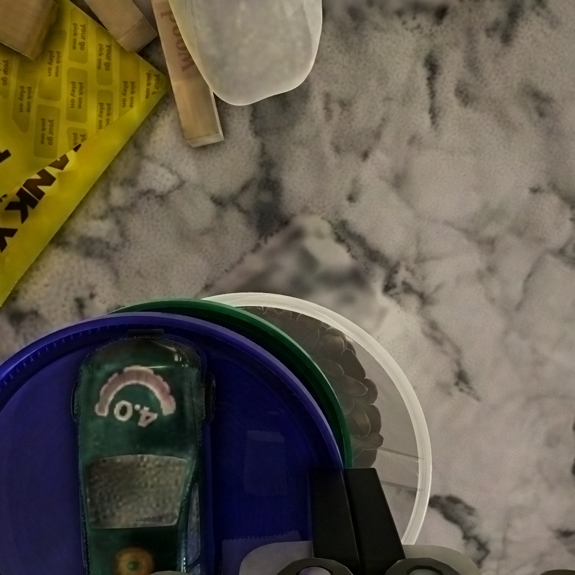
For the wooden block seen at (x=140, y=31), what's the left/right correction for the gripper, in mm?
Left: 71 mm.
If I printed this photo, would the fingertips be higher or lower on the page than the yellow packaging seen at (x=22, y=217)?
Lower.
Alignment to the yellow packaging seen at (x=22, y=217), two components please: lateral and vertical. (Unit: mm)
Left: 129 mm, up: 63 mm.
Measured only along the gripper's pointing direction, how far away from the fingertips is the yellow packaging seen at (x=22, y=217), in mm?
143 mm.
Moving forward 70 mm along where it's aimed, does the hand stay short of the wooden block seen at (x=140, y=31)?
Yes.
